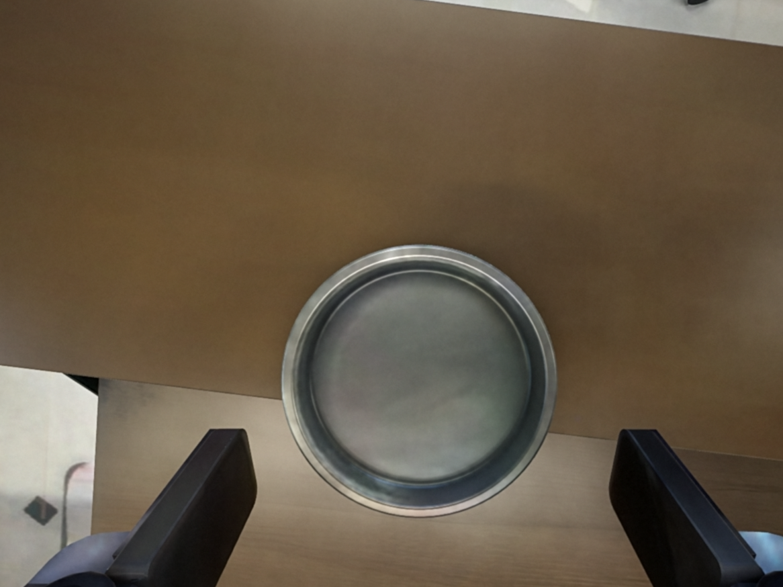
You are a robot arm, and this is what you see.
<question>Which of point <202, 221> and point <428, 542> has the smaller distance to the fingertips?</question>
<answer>point <202, 221></answer>
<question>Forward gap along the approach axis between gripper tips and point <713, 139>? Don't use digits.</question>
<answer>seventy millimetres</answer>
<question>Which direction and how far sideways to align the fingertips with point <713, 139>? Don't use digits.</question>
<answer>one hundred millimetres to the right</answer>
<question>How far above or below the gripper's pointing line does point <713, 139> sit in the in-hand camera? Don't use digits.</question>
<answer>seventy-three millimetres up</answer>
